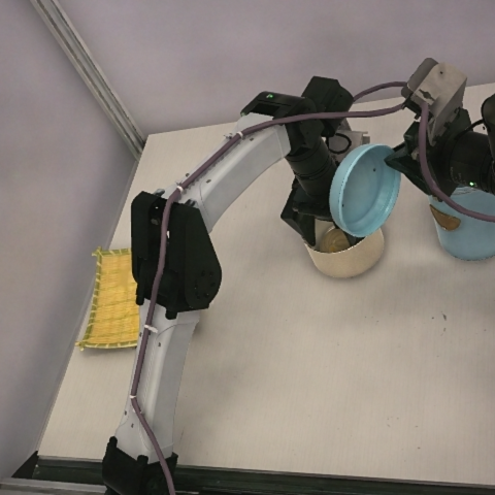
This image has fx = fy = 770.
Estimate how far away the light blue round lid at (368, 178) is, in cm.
90.0
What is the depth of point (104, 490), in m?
1.125
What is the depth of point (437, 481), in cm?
94.1
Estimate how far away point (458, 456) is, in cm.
94.9
